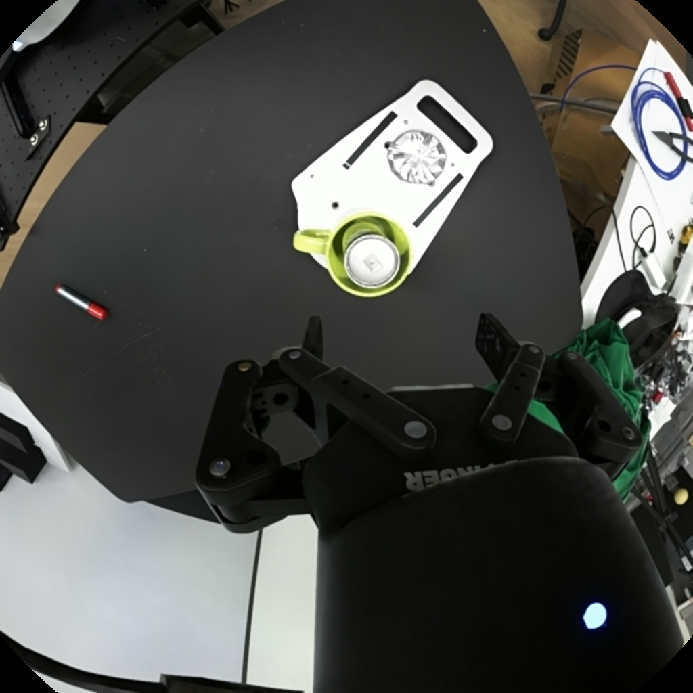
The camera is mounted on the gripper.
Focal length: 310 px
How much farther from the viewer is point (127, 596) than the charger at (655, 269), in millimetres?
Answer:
~229 mm.
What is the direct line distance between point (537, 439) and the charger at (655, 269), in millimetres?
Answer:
~689 mm.
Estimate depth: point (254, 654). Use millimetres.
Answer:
~621 mm.
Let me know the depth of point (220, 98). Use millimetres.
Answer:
~286 mm.
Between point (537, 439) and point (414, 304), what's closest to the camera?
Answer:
Point (537, 439).
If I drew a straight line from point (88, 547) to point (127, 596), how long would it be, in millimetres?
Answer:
~249 mm.
